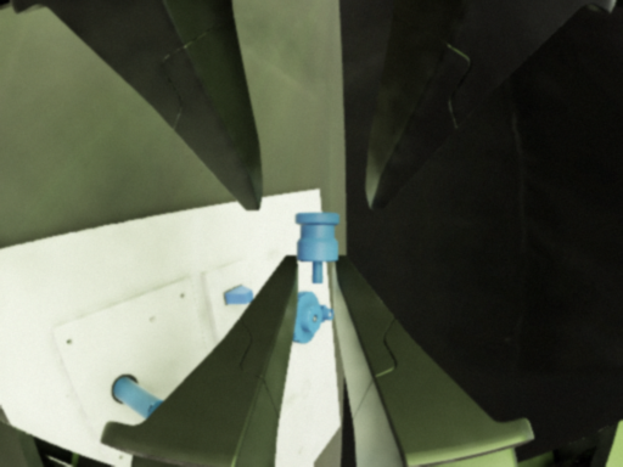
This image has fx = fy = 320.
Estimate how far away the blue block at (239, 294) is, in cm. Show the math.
Real size: about 2.2 cm
Edge pixels: (225, 294), (252, 294)
Size in the image = 252 - 225 = 27 px
Depth = focal length * real size / size in the image = 320 * 2.2 / 27 = 26.1 cm
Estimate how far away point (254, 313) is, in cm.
7.8
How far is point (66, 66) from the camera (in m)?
0.14
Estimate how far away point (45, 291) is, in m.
0.14
